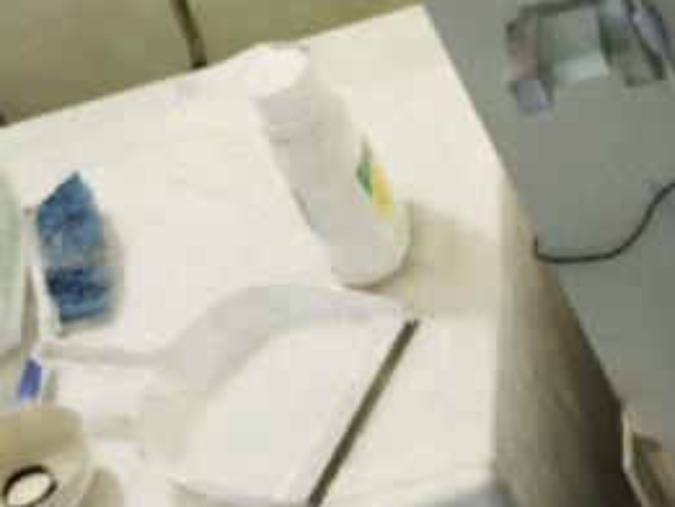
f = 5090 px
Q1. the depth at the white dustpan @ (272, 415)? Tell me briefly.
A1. That's 4.47m.

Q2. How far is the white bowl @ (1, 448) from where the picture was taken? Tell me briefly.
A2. About 4.55m from the camera.

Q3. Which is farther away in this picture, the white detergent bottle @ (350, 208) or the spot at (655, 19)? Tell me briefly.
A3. The white detergent bottle @ (350, 208) is farther.

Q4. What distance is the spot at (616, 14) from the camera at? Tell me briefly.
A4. Around 3.97m.

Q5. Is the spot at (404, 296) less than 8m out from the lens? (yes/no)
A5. Yes.

